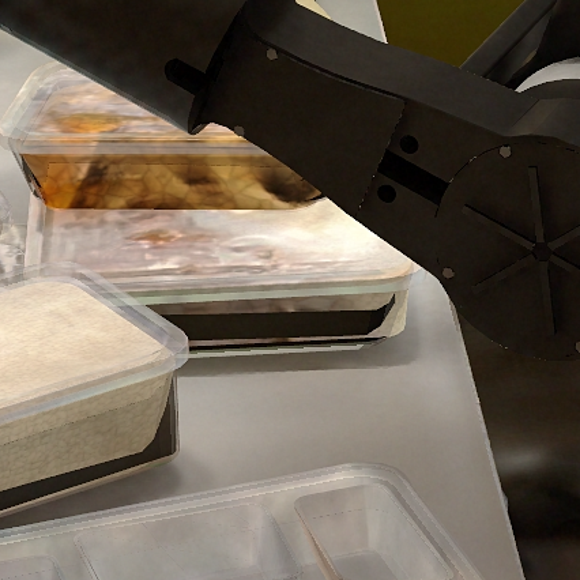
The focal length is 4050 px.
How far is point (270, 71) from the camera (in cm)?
123.6
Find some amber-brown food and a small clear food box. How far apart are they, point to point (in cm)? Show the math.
Amber-brown food: pixel (100, 177), depth ≈ 189.3 cm
Small clear food box: pixel (34, 162), depth ≈ 189.4 cm
Offset across the image ≈ 3.1 cm
Depth offset = 189.4 - 189.3 = 0.1 cm
Total distance = √(offset across the image² + depth offset²) = √(3.1² + 0.1²) = 3.1 cm
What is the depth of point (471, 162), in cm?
122.1
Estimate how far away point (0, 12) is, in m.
1.259
